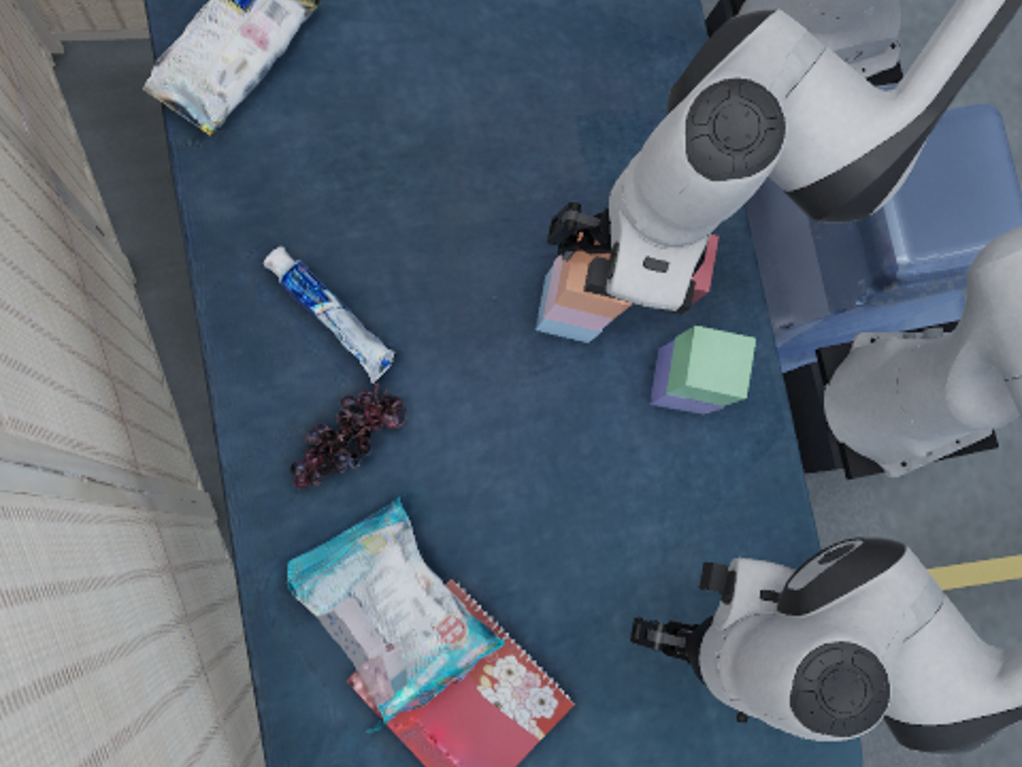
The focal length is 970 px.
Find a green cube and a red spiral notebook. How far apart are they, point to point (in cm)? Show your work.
Green cube: at (693, 369), depth: about 107.2 cm
Red spiral notebook: at (501, 719), depth: about 113.9 cm
Difference in the image plane: about 45.9 cm
Depth difference = 113.9 - 107.2 = 6.7 cm
Straight-line distance = sqrt(difference in the image plane^2 + depth difference^2) = sqrt(45.9^2 + 6.7^2) = 46.4 cm
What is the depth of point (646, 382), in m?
1.210
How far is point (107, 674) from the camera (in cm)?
82.0
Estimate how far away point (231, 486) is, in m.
1.147
